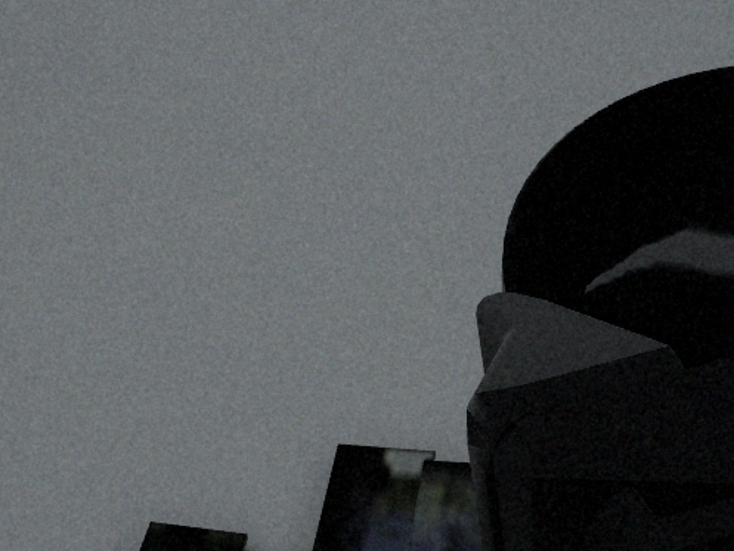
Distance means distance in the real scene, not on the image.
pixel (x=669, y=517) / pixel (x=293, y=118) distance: 0.333 m
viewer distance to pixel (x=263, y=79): 0.822 m
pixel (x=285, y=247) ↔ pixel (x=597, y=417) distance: 0.293 m
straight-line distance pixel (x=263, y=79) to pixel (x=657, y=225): 0.231 m
